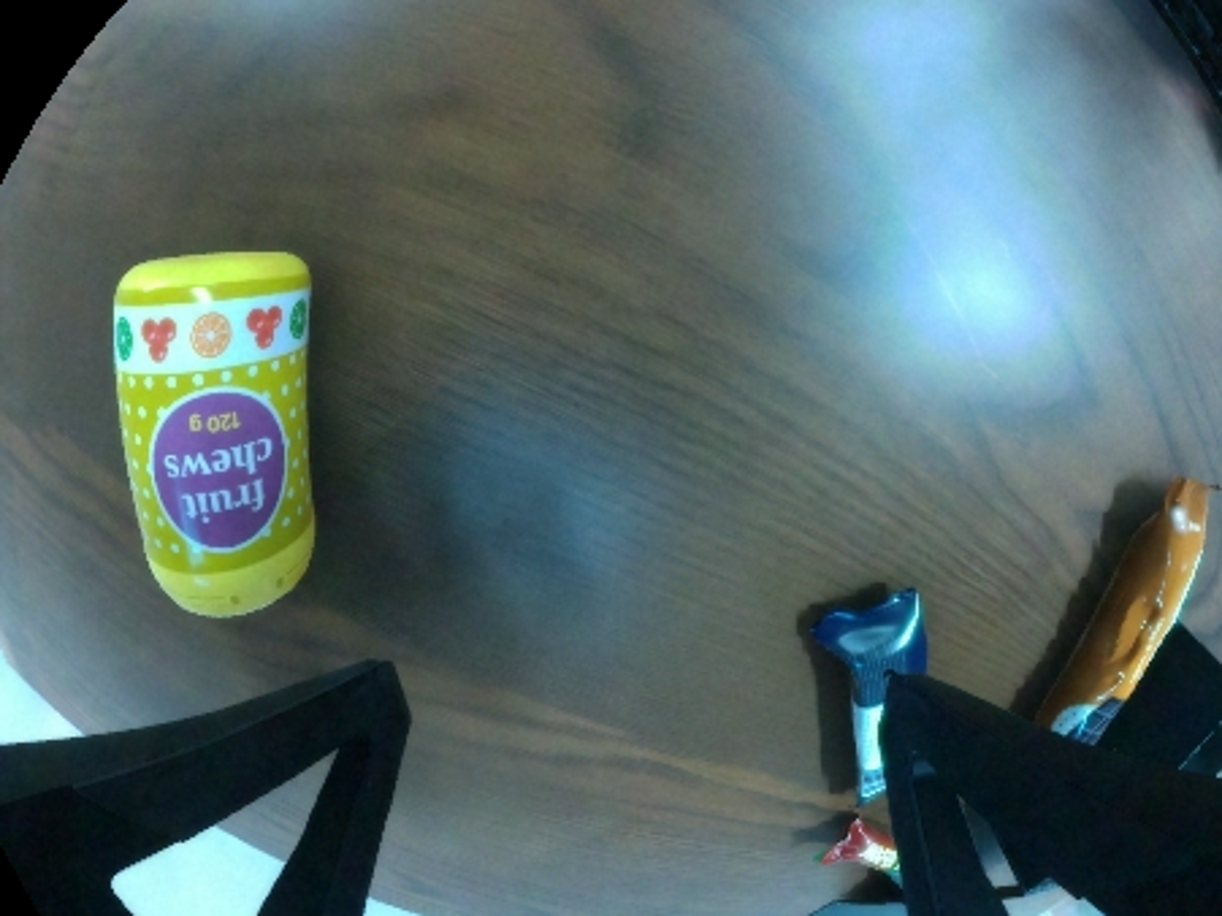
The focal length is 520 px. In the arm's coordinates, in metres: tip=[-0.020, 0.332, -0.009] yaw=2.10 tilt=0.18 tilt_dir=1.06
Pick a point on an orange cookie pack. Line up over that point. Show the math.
Orange cookie pack: pixel (1155, 546)
Spot straight below the gripper: (628, 484)
Offset right in the picture ≈ 0.218 m
Offset up in the picture ≈ -0.023 m
Picture right, in the arm's axes = (cos(yaw), sin(yaw)) = (cos(2.10), sin(2.10)) = (-0.505, 0.863)
Picture up, in the arm's axes = (-sin(yaw), cos(yaw)) = (-0.863, -0.505)
Move = offset right × picture right + offset up × picture up = 0.218 × (-0.505, 0.863) + (-0.023) × (-0.863, -0.505) = (-0.090, 0.200) m
Goal = tip + move = (-0.020, 0.332) + (-0.090, 0.200) = (-0.110, 0.532) m
Length of the move = √((-0.090)² + 0.200²) = 0.219 m
Lined up to begin with (within 0.02 m)? 0.219 ≥ 0.02, so no
